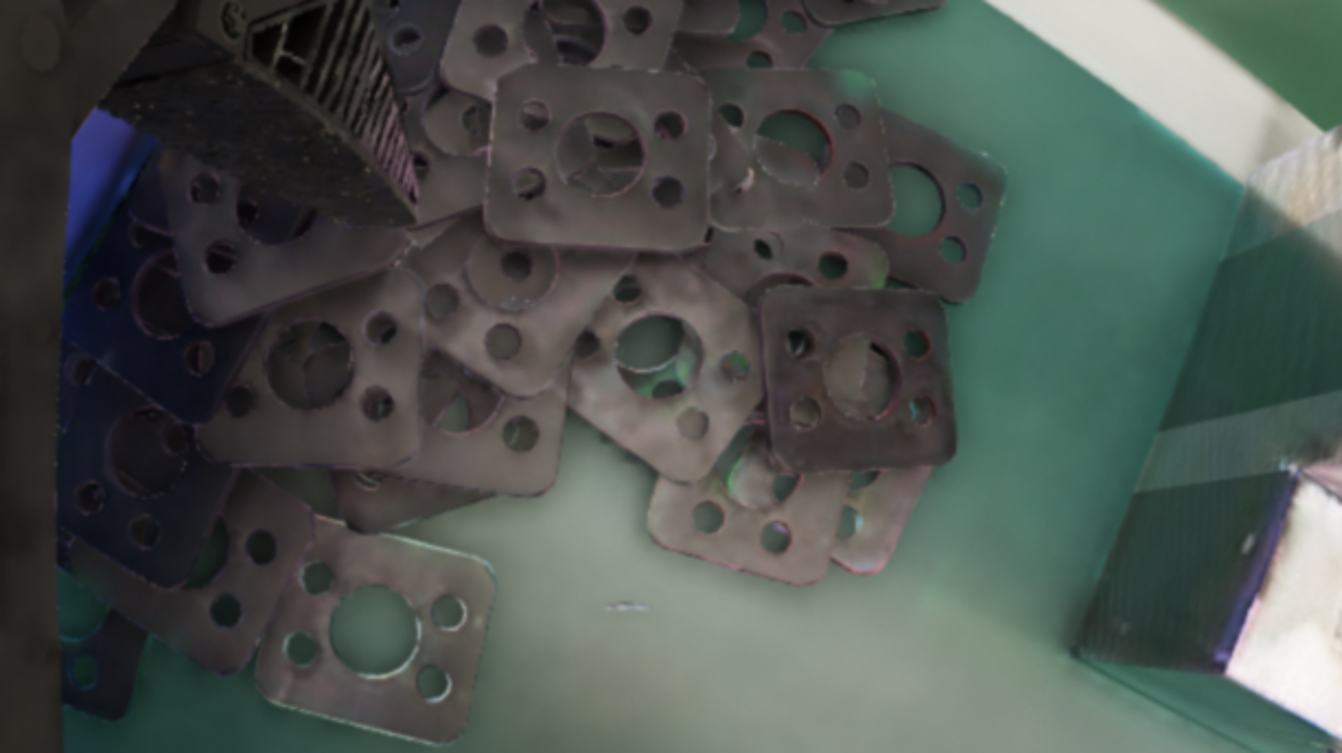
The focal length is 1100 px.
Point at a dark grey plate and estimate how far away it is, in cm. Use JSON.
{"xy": [846, 309], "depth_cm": 30.4}
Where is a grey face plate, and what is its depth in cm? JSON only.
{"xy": [373, 559], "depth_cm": 27.0}
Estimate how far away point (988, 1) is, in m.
0.348
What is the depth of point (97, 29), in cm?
8.6
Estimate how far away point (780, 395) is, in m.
0.292
